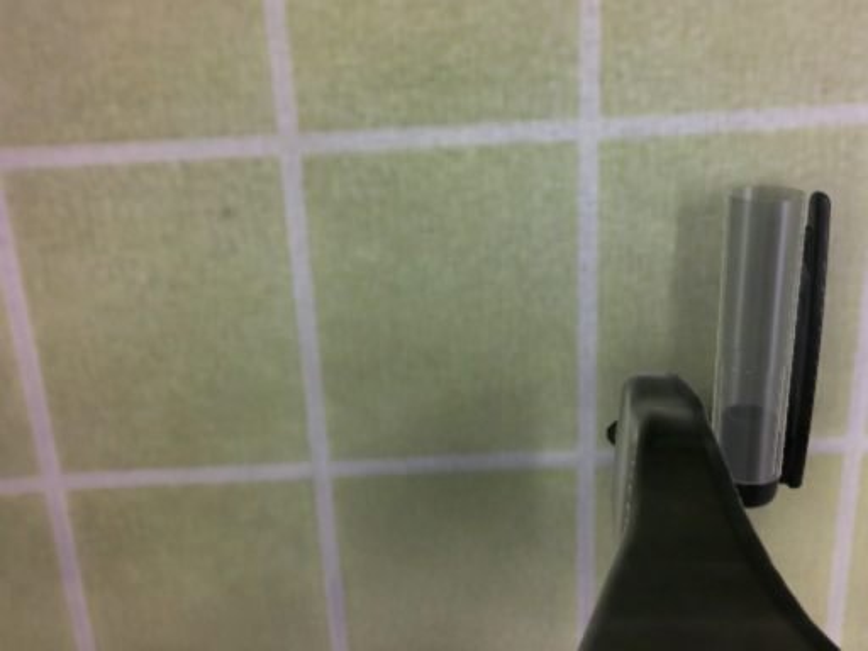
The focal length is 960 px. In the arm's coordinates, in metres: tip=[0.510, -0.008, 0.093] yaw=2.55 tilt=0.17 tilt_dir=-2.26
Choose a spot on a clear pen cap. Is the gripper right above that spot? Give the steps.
Clear pen cap: pixel (745, 426)
Spot straight below the gripper: (762, 402)
Offset right in the image ≈ -0.001 m
Offset up in the image ≈ -0.003 m
Image right, in the arm's axes = (cos(yaw), sin(yaw)) = (cos(2.55), sin(2.55)) = (-0.830, 0.558)
Image up, in the arm's axes = (-sin(yaw), cos(yaw)) = (-0.558, -0.830)
Move = offset right × image right + offset up × image up = -0.001 × (-0.830, 0.558) + (-0.003) × (-0.558, -0.830) = (0.003, 0.002) m
New position = tip + move = (0.510, -0.008) + (0.003, 0.002) = (0.513, -0.006) m
Length of the move = √(0.003² + 0.002²) = 0.004 m
Lined up (within 0.02 m)? 0.004 < 0.02, so yes
